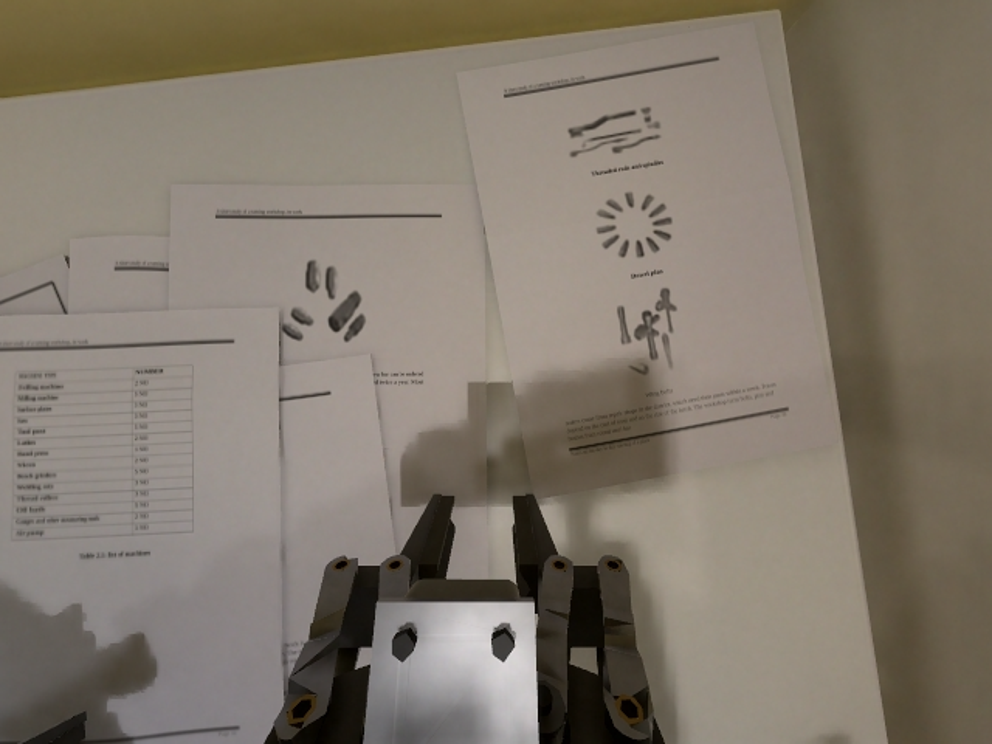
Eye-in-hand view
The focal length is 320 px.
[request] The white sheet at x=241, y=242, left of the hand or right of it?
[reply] left
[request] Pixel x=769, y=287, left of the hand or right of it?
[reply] right
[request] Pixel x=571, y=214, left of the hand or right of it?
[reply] right
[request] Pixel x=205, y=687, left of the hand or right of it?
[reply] left
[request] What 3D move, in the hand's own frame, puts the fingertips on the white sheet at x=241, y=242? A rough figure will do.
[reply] left 0.16 m, up 0.16 m, forward 0.05 m
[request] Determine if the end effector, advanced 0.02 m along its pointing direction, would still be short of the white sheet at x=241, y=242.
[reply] yes
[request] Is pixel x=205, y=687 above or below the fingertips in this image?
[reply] below
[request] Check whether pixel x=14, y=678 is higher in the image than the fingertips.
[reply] no
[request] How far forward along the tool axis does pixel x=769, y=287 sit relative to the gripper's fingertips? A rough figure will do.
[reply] about 0.06 m
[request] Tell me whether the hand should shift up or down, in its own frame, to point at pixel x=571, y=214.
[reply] up
